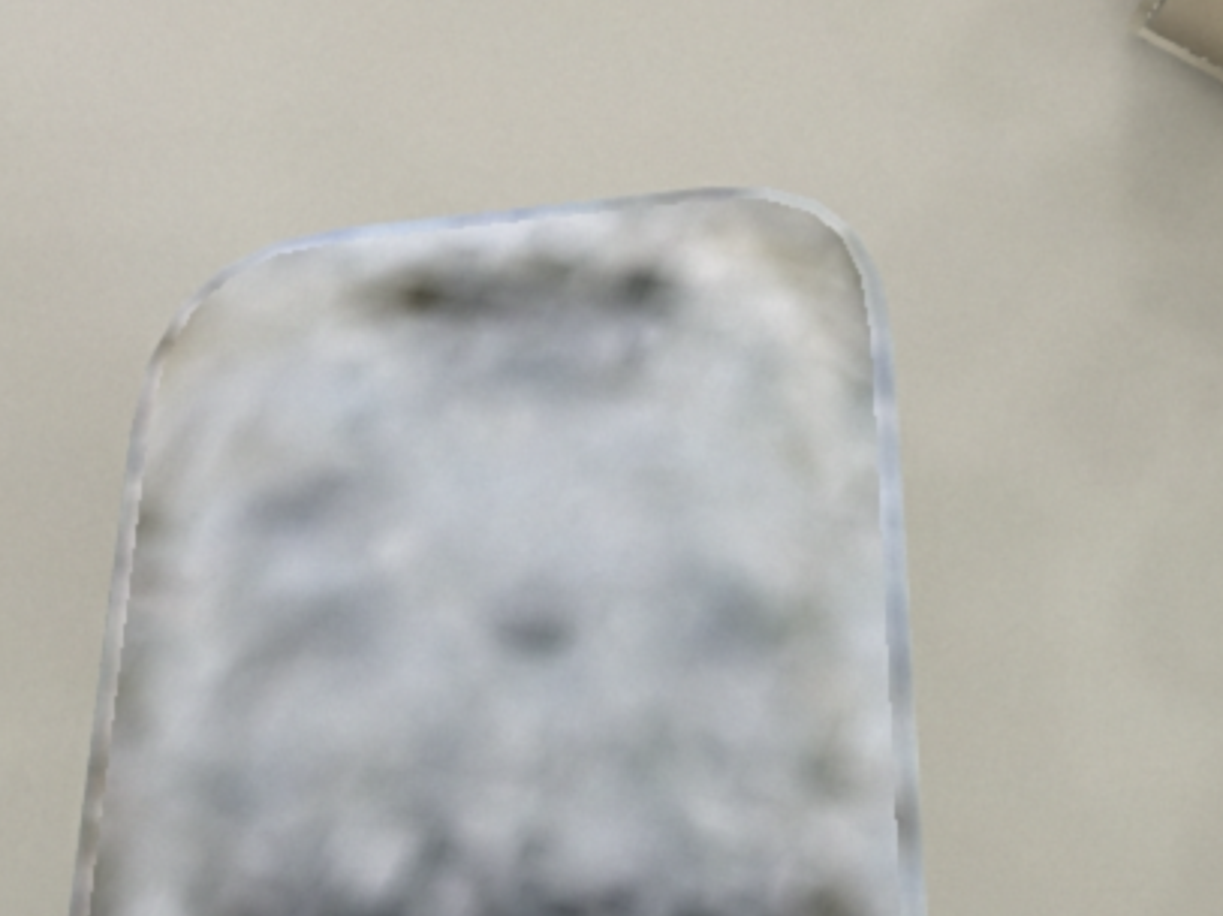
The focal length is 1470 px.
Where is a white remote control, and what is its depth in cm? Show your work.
Position in the image: (634, 736)
Opposite edges: (81, 809), (921, 809)
Apparent size = 921 − 81 = 840 px
Real size ≈ 5.0 cm
Depth = focal length × real size ÷ apparent size = 1470 × 5.0 ÷ 840 = 8.8 cm
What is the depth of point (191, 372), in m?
0.10
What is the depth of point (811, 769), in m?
0.09
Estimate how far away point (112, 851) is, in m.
0.09
